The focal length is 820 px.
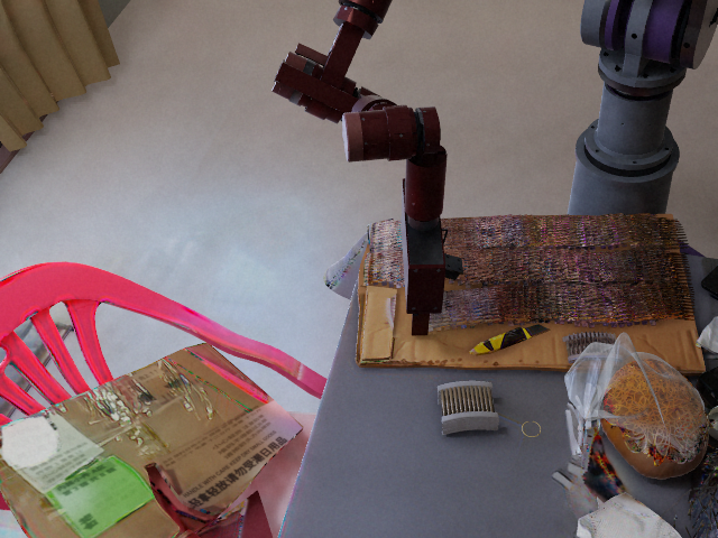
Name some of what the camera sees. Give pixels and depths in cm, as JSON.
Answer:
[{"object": "pink plastic armchair", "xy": [74, 291], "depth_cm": 126.5}, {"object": "brown cardboard sheet", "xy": [375, 348], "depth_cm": 109.5}, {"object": "thin dark bristly strips", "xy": [663, 271], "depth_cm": 112.1}]

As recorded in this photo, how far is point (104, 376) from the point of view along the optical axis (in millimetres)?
1308

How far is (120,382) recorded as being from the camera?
51.15 inches

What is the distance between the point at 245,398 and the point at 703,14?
891 mm

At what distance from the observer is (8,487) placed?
1.097 m

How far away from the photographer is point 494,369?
106.0cm

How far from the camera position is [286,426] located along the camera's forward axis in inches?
52.66

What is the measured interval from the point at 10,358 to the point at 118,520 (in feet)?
0.966

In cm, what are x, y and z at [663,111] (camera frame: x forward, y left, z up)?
(121.4, -45.3, 23.5)

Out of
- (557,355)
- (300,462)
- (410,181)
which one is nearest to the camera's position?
(410,181)

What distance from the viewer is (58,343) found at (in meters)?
1.254

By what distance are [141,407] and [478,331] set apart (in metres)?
0.545

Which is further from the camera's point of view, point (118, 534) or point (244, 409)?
point (244, 409)

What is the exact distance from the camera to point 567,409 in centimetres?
101.2

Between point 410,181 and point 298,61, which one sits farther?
point 298,61

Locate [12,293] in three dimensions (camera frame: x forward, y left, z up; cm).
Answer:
(119.1, 50.6, -3.5)

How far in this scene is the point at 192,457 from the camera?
4.047 feet

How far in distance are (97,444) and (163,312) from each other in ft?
0.803
